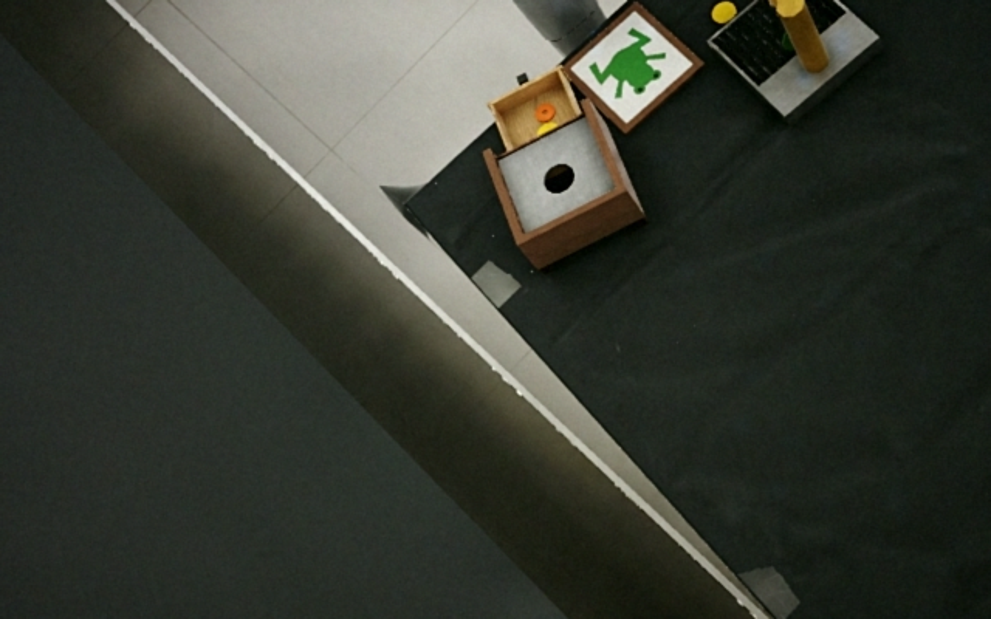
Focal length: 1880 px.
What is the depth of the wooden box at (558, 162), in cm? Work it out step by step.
True size ≈ 15.1 cm
Endpoints: (495, 189), (613, 140)
Apparent size = √((613 - 495)² + (189 - 140)²) = 128 px
Depth = focal length · true size / apparent size = 1880 · 15.1 / 128 = 221.8 cm
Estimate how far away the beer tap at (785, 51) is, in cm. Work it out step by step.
True size ≈ 14.9 cm
Endpoints: (747, 84), (842, 4)
Apparent size = √((842 - 747)² + (84 - 4)²) = 124 px
Depth = focal length · true size / apparent size = 1880 · 14.9 / 124 = 225.9 cm
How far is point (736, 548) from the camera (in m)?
2.033
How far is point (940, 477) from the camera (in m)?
1.979
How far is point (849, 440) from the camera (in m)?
2.035
